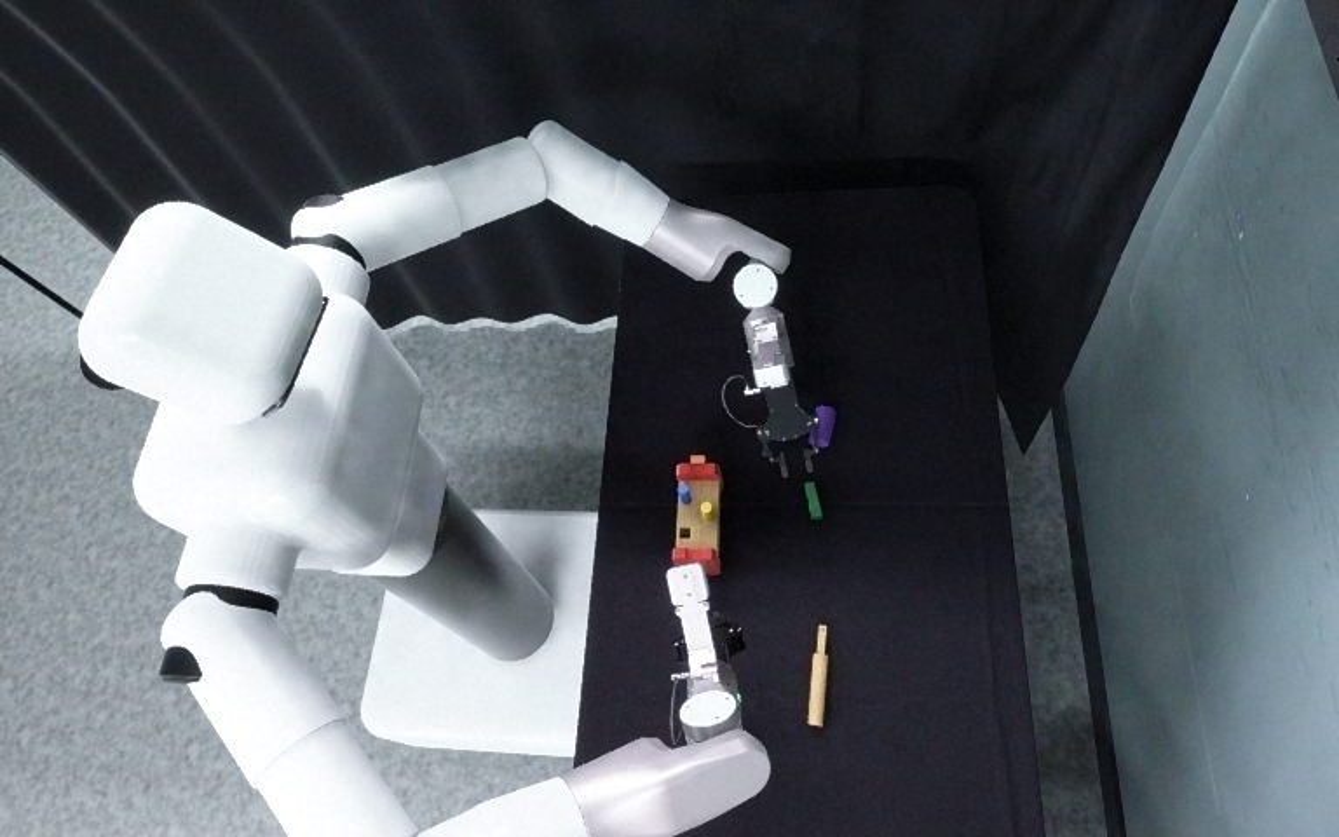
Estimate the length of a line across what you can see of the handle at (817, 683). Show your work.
Physical size ~ 12.9 cm
Edges: (815, 725), (822, 626)
Size in pixels = sqrt((822 - 815)**2 + (725 - 626)**2) = 99 px
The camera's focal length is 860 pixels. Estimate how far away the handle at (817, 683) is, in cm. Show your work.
Distance from the camera = focal length * physical size / size in pixels = 860 * 12.9 / 99 = 112.1 cm
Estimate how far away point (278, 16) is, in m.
1.514
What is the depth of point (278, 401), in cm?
72.4
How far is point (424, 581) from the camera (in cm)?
120.2
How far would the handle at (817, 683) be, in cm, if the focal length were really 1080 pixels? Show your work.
Distance from the camera = focal length * physical size / size in pixels = 1080 * 12.9 / 99 = 140.7 cm
